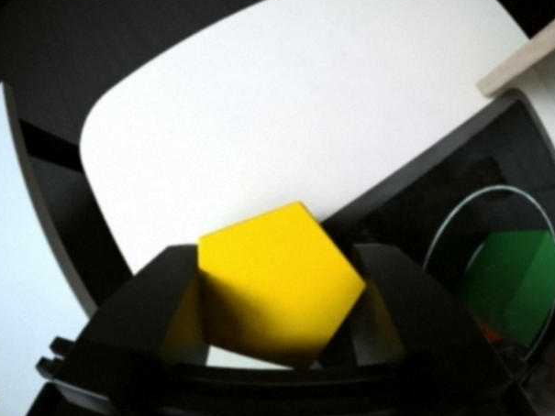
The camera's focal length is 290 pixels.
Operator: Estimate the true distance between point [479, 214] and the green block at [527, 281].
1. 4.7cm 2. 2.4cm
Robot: 1. 4.7cm
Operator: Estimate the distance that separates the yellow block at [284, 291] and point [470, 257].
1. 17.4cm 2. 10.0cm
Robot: 2. 10.0cm
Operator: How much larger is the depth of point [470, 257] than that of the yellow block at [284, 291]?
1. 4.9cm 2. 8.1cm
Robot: 1. 4.9cm
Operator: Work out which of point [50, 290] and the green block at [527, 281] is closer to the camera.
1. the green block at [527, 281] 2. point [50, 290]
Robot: 1. the green block at [527, 281]
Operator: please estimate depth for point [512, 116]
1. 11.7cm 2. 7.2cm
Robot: 1. 11.7cm
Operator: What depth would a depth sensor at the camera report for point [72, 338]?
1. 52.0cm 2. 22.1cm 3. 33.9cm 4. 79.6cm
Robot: 2. 22.1cm
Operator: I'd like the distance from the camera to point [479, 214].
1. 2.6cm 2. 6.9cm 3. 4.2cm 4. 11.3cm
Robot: 4. 11.3cm
